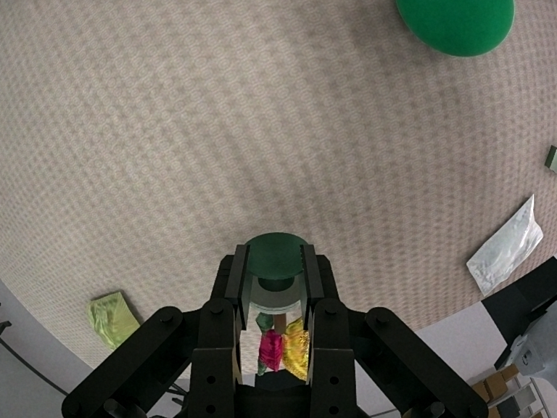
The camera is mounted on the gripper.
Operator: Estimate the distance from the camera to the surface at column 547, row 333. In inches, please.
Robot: 9.4 in
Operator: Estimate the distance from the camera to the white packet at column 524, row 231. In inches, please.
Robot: 6.8 in
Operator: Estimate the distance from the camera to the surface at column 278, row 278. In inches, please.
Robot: 4.2 in
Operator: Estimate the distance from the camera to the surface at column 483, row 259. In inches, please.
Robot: 7.6 in
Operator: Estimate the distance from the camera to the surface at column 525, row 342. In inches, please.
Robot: 11.3 in
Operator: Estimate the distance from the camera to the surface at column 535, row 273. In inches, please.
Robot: 12.5 in
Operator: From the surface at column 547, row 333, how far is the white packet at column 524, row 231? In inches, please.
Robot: 12.0 in
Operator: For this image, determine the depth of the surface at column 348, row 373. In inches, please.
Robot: 2.4 in
